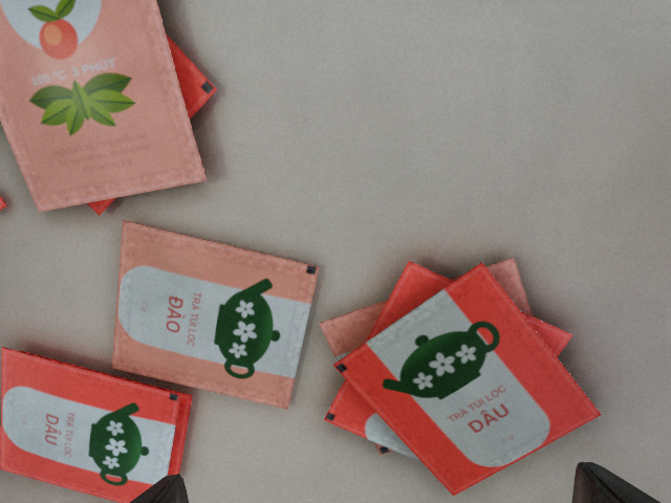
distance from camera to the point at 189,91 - 0.158 m
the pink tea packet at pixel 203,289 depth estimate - 0.180 m
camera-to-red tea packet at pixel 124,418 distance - 0.196 m
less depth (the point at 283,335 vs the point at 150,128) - The point at 150,128
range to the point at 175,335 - 0.187 m
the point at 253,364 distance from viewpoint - 0.189 m
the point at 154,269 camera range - 0.180 m
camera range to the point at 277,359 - 0.188 m
